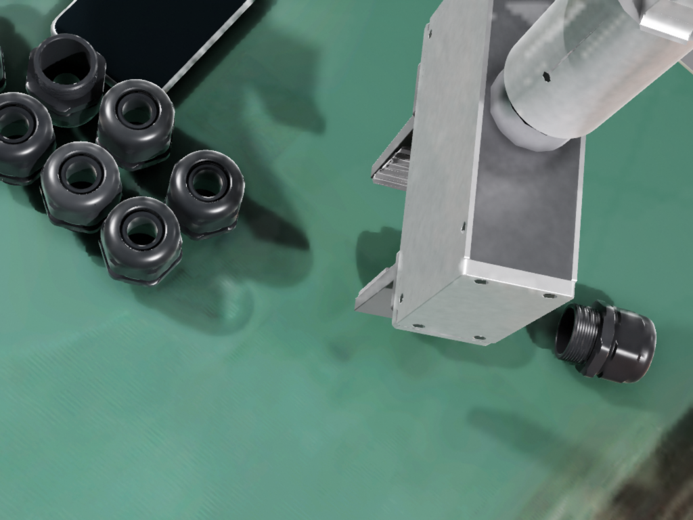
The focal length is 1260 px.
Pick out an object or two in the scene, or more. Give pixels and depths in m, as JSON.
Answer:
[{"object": "gland", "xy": [47, 63], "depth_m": 0.677}]

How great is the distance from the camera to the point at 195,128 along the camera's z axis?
2.333 ft

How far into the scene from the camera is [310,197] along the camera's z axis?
0.71 m

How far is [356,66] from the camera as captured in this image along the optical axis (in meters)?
0.74

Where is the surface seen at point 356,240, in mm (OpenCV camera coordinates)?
(6, -11, 709)

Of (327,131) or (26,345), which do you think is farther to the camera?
(327,131)

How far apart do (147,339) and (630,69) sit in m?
0.35

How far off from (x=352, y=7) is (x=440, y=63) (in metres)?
0.24

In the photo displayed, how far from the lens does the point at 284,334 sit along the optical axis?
685 mm

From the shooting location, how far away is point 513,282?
0.45 meters

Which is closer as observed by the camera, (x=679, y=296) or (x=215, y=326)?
(x=215, y=326)

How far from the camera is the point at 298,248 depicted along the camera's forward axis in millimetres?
701

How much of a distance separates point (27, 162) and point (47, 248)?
0.05m

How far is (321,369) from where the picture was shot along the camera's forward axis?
0.68 meters

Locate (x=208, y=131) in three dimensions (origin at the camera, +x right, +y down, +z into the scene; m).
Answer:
(-0.078, -0.072, 0.712)

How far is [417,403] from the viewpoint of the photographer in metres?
0.69

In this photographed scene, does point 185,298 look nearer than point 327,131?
Yes

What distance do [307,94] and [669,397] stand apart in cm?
26.9
